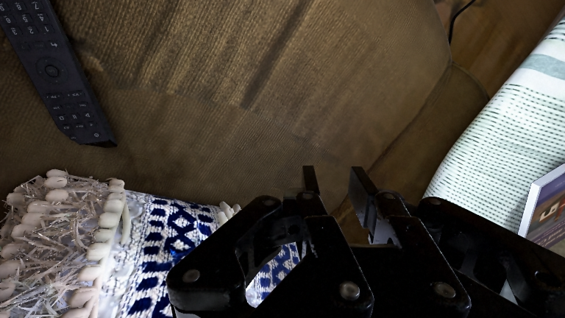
fingers -> the dark gray remote: lateral, vertical, depth?
In gripper coordinates, the offset from the fingertips to the dark gray remote is 10.5 in to the left, 2.6 in up and 4.5 in forward.
Homework: given the wrist camera view, must the robot's hand move up or down to point directly at point (110,190)?
To aim directly at point (110,190), the end effector must shift, in its own camera frame, down.
Gripper needs to go left or right to reach point (86,177)?
Horizontally, point (86,177) is offset from the gripper to the left.
What's the depth of point (110,190) in this frame?
The z-distance from the camera to point (110,190) is 12.0 in.
left or right for point (110,190)
From the hand's current position, point (110,190) is to the left.
What is the distance between the camera and point (86,177)?
The camera depth at point (86,177) is 12.1 in.
